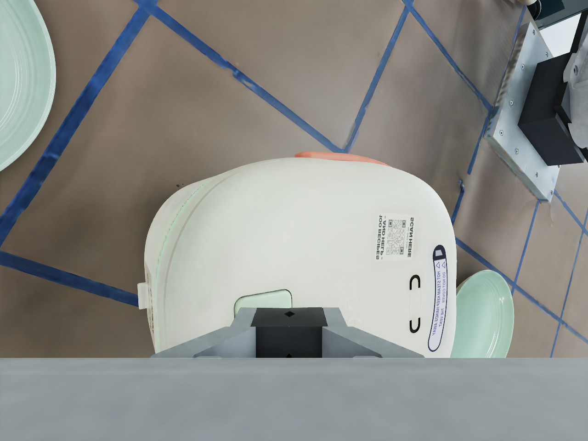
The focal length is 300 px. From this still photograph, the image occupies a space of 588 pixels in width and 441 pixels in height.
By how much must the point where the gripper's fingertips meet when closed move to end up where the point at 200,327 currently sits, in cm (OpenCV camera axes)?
(-3.5, 0.8, 2.5)

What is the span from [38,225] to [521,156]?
710 millimetres

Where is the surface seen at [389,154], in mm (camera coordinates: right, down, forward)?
(131, -91, 417)

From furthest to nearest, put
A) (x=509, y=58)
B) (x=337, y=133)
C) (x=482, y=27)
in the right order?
(x=509, y=58) → (x=482, y=27) → (x=337, y=133)

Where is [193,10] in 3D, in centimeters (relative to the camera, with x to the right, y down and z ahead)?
(-9.5, -19.8, 28.5)

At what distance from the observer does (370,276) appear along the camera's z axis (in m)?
0.155

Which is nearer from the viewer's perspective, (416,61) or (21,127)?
(21,127)

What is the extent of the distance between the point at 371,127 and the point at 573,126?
384 mm

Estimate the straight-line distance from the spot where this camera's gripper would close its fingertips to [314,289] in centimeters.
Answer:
4.7

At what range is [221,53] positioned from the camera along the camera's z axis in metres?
0.299

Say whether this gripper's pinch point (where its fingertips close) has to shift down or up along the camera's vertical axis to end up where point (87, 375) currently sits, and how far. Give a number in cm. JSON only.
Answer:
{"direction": "up", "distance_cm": 1.6}

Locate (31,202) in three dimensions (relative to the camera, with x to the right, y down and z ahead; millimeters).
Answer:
(-202, -14, 233)

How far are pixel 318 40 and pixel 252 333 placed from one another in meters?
0.369

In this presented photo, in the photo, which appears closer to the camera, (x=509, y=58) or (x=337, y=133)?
(x=337, y=133)

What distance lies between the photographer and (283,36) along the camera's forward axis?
13.05 inches

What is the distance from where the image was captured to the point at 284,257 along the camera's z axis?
0.427 feet

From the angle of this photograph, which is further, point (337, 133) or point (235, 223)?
point (337, 133)

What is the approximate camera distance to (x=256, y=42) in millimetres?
316

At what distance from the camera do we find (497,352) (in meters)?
0.542

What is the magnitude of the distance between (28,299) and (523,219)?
765mm

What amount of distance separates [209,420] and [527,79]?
2.445 ft

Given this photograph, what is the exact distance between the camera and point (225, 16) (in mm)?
300

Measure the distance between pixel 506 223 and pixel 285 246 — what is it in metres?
0.600

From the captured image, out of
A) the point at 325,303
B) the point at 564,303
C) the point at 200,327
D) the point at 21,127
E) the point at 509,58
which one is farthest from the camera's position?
the point at 564,303

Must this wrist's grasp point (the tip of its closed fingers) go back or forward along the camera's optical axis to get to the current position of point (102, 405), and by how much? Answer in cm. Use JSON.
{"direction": "back", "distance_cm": 6.3}

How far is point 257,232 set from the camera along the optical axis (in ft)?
0.409

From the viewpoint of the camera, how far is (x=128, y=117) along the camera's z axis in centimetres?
26.3
